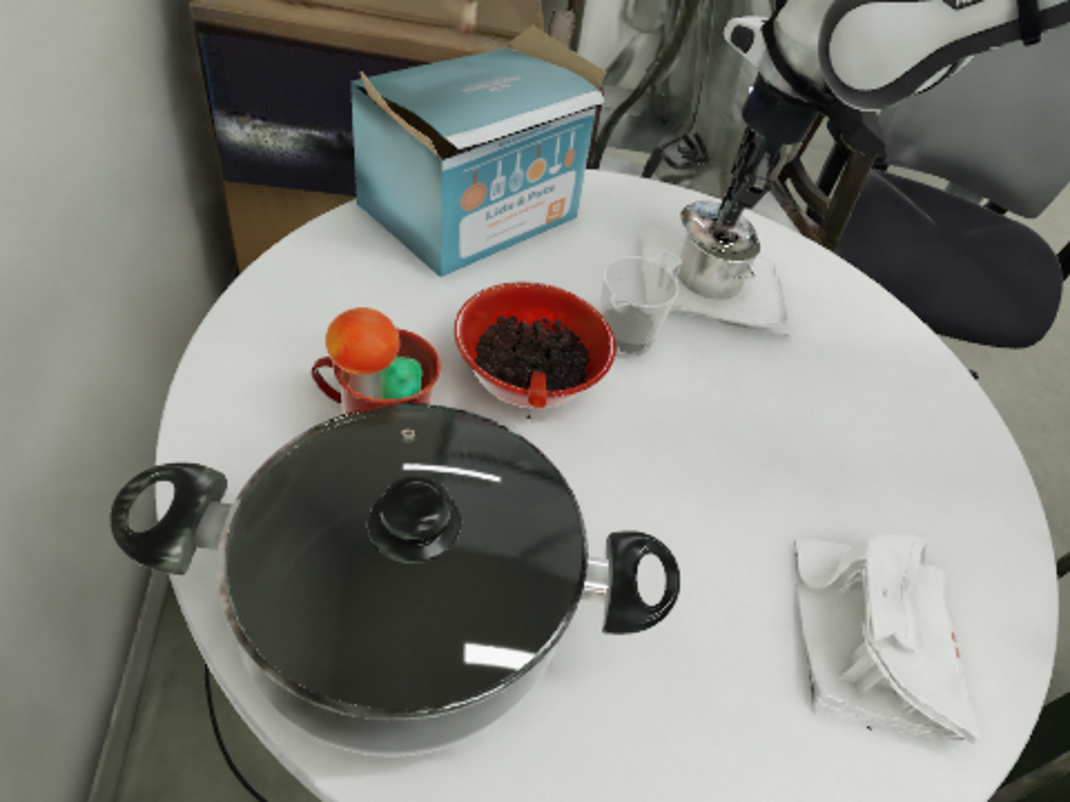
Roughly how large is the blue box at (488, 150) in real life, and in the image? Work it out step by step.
True size ≈ 28.7 cm
Edges: (357, 186), (592, 122)
Apparent size = √((592 - 357)² + (186 - 122)²) = 244 px
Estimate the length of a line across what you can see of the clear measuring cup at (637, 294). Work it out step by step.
True size ≈ 11.0 cm
Edges: (629, 356), (643, 258)
Apparent size = √((643 - 629)² + (356 - 258)²) = 99 px
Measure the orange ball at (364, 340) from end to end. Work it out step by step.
True size ≈ 5.9 cm
Edges: (325, 340), (399, 340)
Apparent size = 399 - 325 = 74 px
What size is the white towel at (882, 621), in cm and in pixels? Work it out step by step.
True size ≈ 16.1 cm
Edges: (871, 537), (898, 732)
Apparent size = √((898 - 871)² + (732 - 537)²) = 197 px
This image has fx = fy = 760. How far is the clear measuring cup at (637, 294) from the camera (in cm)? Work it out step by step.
Depth = focal length · true size / apparent size = 760 · 11.0 / 99 = 84.4 cm
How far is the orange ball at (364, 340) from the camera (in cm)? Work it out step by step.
Depth = focal length · true size / apparent size = 760 · 5.9 / 74 = 60.6 cm
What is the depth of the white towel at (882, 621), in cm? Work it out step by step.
Depth = focal length · true size / apparent size = 760 · 16.1 / 197 = 62.1 cm
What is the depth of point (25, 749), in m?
0.886
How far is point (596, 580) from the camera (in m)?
0.552
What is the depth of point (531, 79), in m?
0.860
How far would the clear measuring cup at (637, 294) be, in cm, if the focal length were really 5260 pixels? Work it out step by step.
Depth = focal length · true size / apparent size = 5260 · 11.0 / 99 = 584.4 cm
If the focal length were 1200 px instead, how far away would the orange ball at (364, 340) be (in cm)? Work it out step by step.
Depth = focal length · true size / apparent size = 1200 · 5.9 / 74 = 95.7 cm
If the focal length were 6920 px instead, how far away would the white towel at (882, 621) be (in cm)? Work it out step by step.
Depth = focal length · true size / apparent size = 6920 · 16.1 / 197 = 565.5 cm
